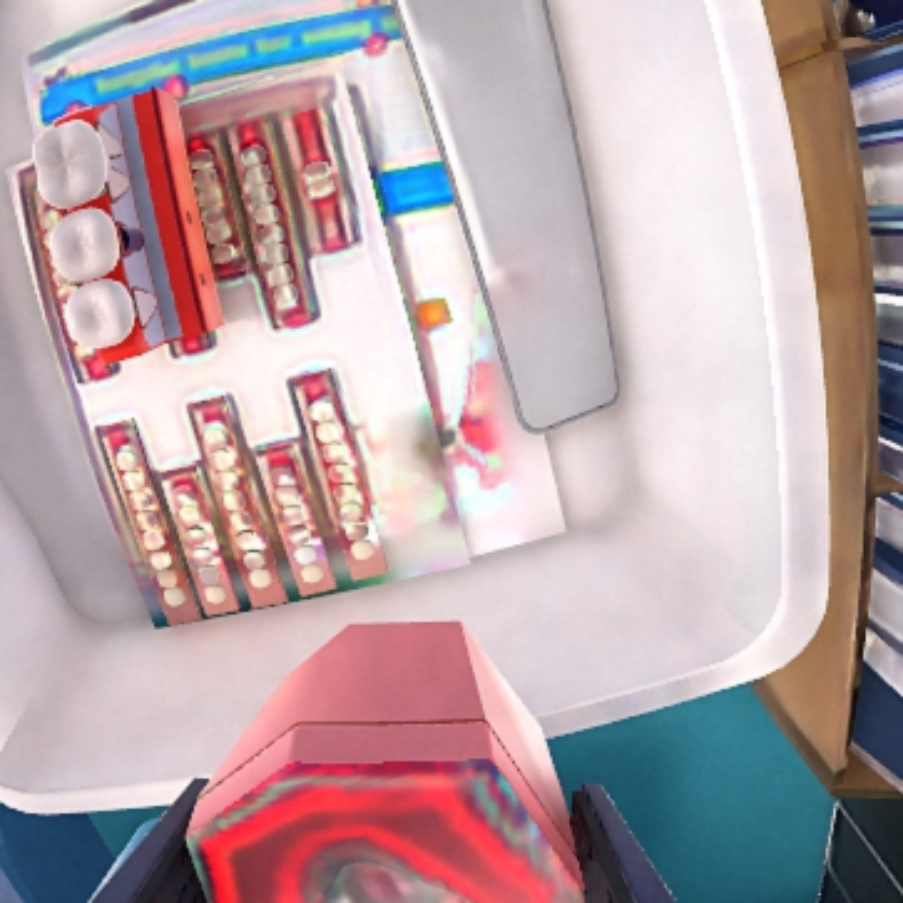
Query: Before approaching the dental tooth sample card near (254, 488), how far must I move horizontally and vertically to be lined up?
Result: Left by 6.1 centimetres / up by 6.4 centimetres.
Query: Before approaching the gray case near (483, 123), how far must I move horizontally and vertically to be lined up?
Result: Right by 2.7 centimetres / up by 19.8 centimetres.
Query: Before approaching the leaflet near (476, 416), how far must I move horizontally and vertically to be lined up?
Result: Right by 2.5 centimetres / up by 9.2 centimetres.
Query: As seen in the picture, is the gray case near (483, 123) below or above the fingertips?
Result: Above.
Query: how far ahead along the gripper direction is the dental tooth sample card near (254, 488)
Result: About 14.9 centimetres.
